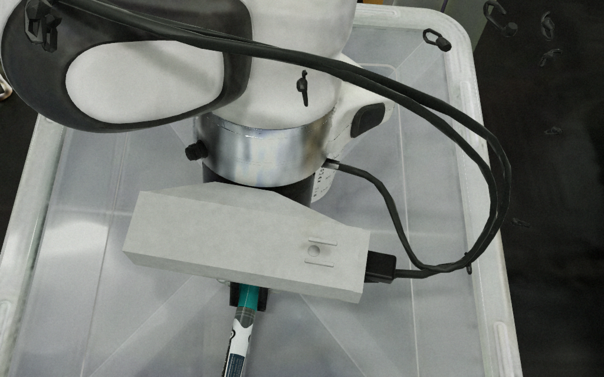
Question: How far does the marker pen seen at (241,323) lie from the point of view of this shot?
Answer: Around 525mm.

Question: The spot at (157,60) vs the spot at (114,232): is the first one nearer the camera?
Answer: Yes.

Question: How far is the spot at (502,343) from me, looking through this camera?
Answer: Around 560mm.

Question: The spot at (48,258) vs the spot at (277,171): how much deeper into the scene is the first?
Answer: Around 193mm.

